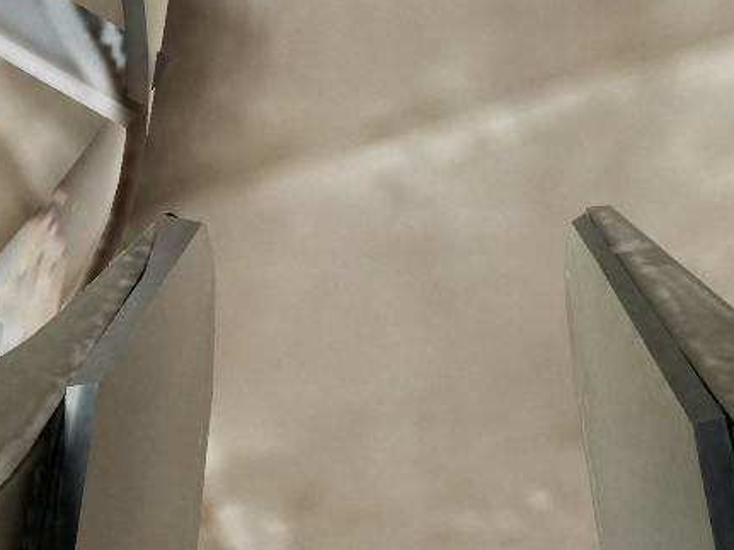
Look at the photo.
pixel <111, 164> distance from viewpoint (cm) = 19.1
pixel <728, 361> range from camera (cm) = 9.8
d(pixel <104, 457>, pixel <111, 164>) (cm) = 10.0
